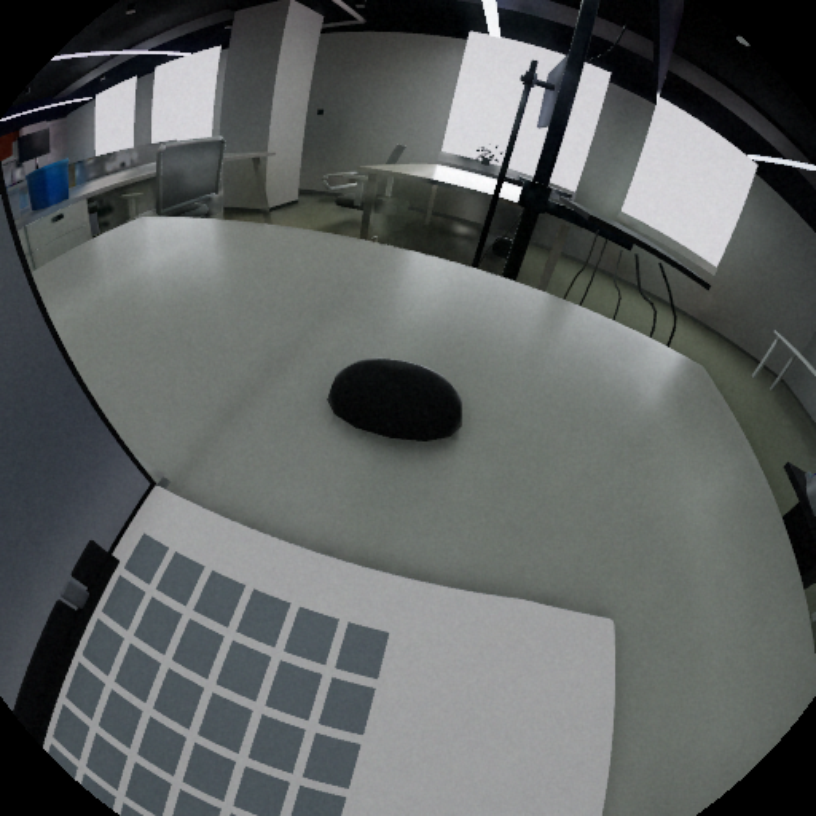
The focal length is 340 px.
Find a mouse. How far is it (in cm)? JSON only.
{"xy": [419, 396], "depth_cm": 20.5}
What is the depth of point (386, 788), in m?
0.069
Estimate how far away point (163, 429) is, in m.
0.182
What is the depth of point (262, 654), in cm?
10.0
